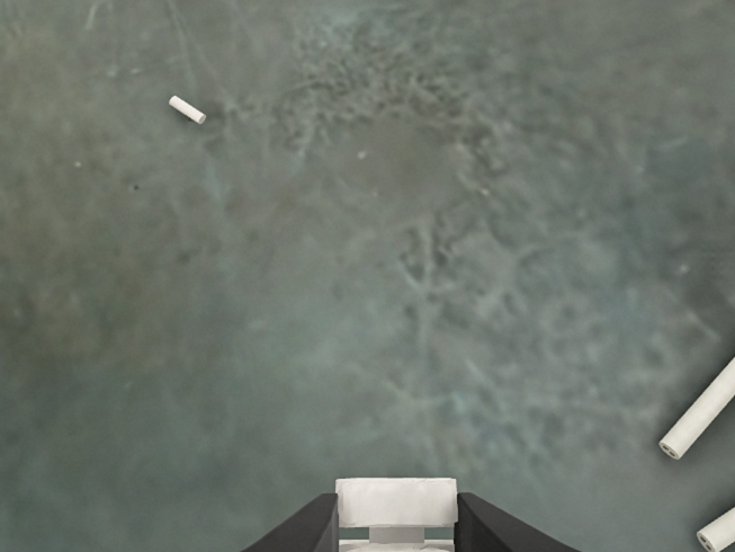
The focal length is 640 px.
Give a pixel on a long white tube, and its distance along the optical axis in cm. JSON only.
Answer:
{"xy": [717, 391], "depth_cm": 16.4}

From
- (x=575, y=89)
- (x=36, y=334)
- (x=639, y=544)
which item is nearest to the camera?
(x=639, y=544)

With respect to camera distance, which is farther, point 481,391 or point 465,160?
point 465,160

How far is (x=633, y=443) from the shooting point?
0.545ft

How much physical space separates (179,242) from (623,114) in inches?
5.48

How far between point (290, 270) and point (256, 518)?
0.07 meters

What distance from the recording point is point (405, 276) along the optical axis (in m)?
0.18

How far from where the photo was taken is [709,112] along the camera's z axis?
196 mm

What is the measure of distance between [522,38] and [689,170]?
6.6 cm

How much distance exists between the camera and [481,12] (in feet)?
0.69

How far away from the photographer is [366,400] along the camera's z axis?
17.1cm

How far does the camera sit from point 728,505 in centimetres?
16.1

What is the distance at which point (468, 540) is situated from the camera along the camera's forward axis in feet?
0.28

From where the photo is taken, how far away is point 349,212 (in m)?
0.19

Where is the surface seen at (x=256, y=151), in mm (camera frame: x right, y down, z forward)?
(-34, -38, 195)

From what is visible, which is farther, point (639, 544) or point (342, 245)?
point (342, 245)

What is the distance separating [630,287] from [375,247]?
72 millimetres

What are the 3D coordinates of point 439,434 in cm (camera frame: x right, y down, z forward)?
(1.9, 4.1, 16.8)
